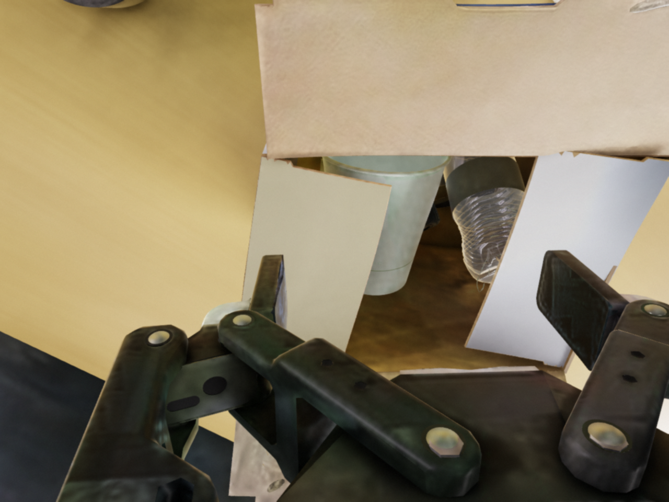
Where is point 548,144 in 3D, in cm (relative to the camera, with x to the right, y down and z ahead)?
(11.9, -6.0, 26.9)

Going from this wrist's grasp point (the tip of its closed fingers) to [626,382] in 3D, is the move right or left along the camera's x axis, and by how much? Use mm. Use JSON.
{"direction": "right", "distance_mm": 26}

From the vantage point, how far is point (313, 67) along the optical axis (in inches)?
9.09

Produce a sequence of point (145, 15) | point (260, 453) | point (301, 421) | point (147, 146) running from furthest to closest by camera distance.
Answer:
point (147, 146) > point (145, 15) > point (260, 453) > point (301, 421)

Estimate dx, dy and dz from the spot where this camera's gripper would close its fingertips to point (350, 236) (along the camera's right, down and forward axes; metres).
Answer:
(-0.017, -0.012, 0.118)

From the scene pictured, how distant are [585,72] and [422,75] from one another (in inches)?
3.21

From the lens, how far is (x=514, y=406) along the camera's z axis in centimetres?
9.1

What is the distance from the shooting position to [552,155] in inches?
10.80

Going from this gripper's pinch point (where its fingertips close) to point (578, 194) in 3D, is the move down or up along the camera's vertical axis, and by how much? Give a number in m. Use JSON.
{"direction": "up", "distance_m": 0.036}

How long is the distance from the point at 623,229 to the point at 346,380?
27.4 cm

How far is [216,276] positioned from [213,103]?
0.199 meters

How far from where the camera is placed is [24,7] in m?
0.442

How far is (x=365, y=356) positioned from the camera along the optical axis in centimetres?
36.1

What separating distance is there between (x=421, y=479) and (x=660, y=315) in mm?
80

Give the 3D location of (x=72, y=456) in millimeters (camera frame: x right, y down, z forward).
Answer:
(-337, 265, 622)

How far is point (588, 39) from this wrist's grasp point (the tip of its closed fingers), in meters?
0.150

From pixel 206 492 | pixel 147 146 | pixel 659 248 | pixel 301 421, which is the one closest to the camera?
pixel 206 492

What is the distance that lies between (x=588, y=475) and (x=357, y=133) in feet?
0.694

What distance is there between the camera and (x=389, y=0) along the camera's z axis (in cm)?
21.4

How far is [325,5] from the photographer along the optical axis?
0.210 metres

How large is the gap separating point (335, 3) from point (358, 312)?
258 mm

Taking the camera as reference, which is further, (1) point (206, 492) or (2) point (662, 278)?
(2) point (662, 278)

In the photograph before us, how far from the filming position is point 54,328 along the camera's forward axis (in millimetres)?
598

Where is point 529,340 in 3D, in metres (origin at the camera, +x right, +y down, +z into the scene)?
(0.137, 0.063, 0.338)

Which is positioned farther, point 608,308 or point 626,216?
point 626,216

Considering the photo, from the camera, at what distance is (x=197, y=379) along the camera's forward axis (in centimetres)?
10.8
